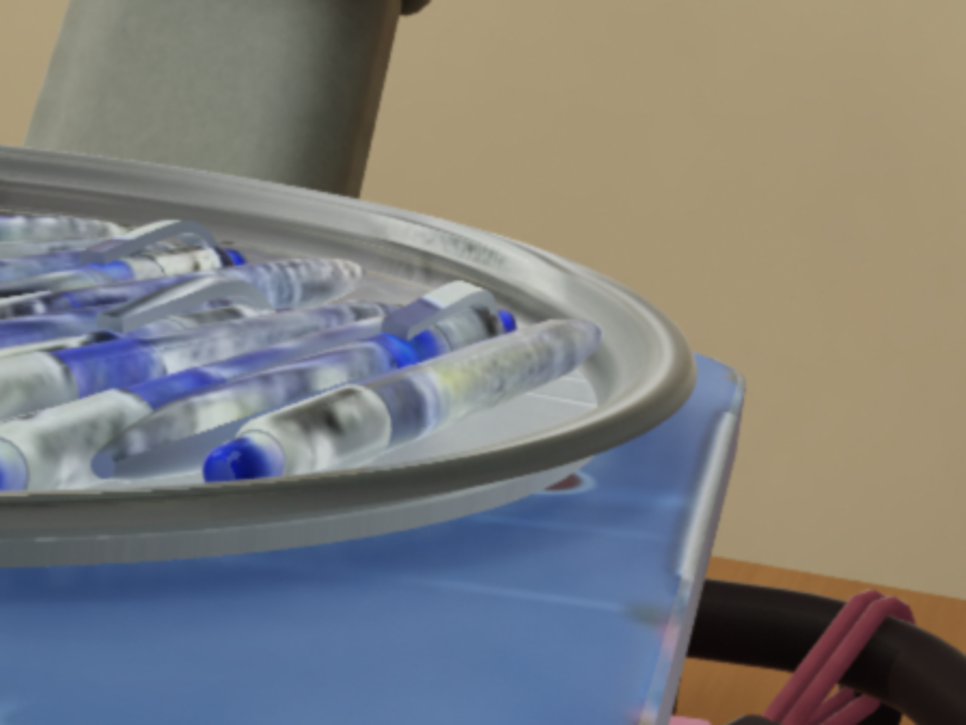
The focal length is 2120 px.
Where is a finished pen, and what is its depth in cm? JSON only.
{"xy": [393, 421], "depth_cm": 27.8}
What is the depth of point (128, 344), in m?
0.28
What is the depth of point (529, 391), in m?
0.34
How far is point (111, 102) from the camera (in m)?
1.08
